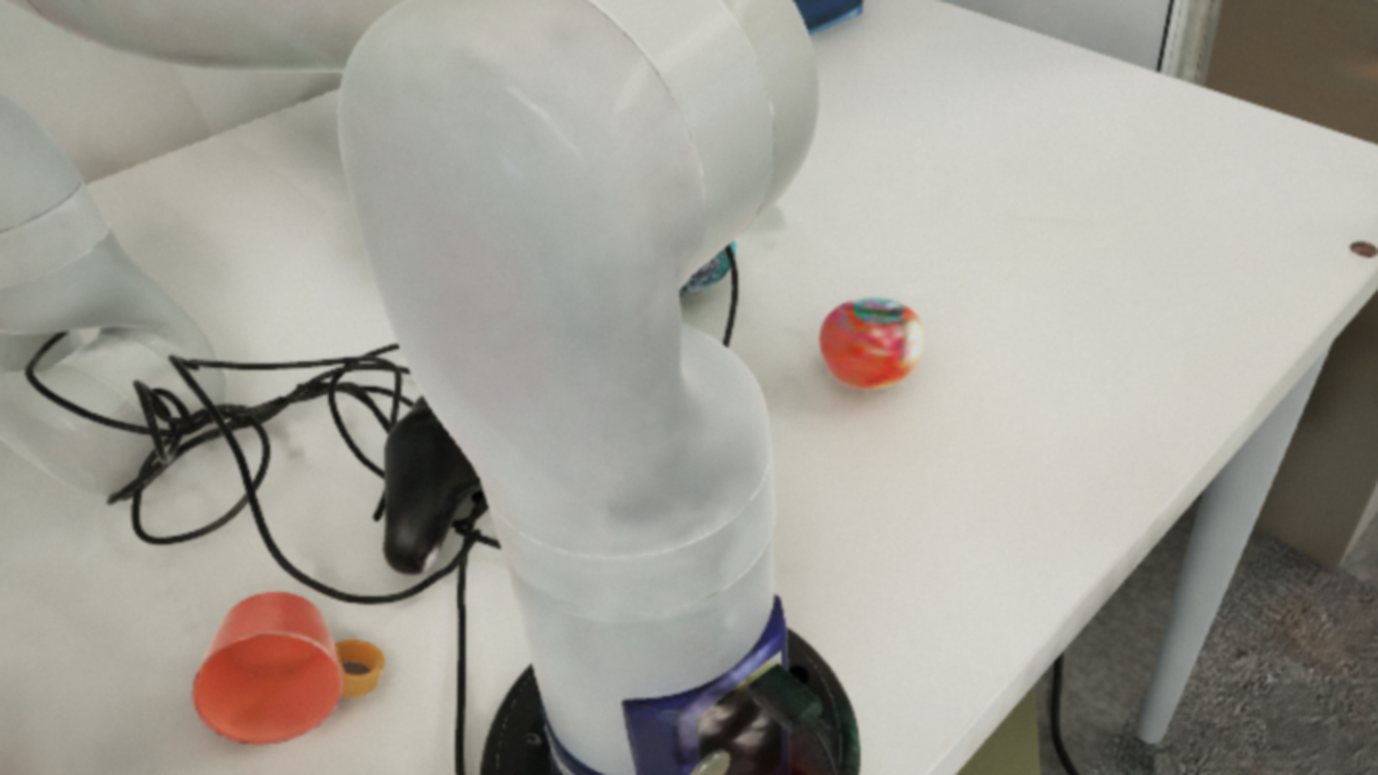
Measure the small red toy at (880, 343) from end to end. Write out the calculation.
Real span ≈ 6.1 cm
Edges: (818, 343), (924, 343)
Span in the image = 924 − 818 = 106 px
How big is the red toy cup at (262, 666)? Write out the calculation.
Real span ≈ 6.1 cm
Edges: (214, 633), (331, 714)
Span in the image = √((331 − 214)² + (714 − 633)²) = 142 px
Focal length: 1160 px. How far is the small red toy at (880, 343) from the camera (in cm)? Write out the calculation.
Depth = focal length × real span ÷ span in the image = 1160 × 6.1 ÷ 106 = 66.8 cm
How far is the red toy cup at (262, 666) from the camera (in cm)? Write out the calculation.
Depth = focal length × real span ÷ span in the image = 1160 × 6.1 ÷ 142 = 49.8 cm
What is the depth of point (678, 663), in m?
0.377
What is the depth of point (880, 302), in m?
0.676
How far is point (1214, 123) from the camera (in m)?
0.941
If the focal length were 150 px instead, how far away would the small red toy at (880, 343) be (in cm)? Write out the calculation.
Depth = focal length × real span ÷ span in the image = 150 × 6.1 ÷ 106 = 8.6 cm
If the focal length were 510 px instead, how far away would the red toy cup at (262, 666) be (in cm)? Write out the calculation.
Depth = focal length × real span ÷ span in the image = 510 × 6.1 ÷ 142 = 21.9 cm
